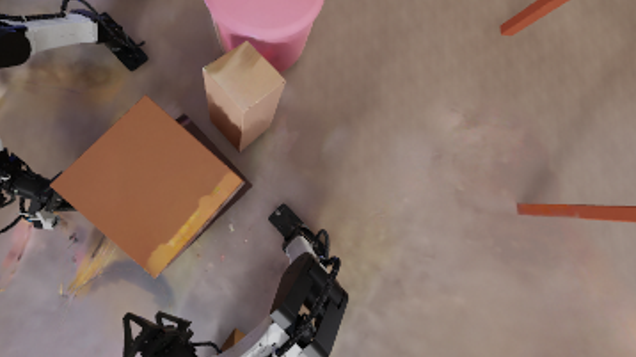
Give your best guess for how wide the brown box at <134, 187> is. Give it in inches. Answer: about 11.6 inches
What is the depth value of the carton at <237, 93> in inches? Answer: about 23.4 inches
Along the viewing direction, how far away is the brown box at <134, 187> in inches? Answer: about 23.1 inches
